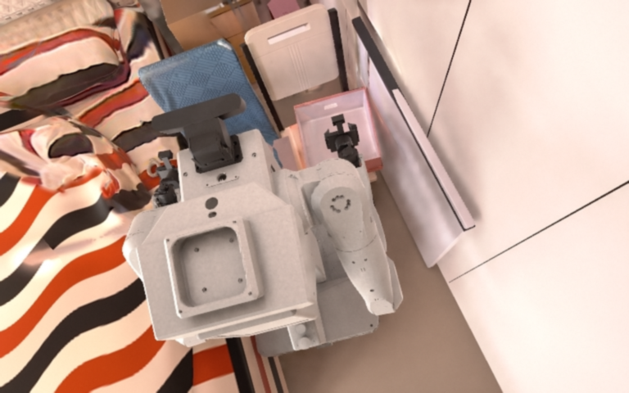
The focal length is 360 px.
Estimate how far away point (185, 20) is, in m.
1.661
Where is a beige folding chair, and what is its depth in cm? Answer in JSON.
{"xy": [288, 40], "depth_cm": 126.3}
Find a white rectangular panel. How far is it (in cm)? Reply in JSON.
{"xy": [439, 221], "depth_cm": 127.3}
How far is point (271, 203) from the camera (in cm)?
60.8
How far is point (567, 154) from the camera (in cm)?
62.5
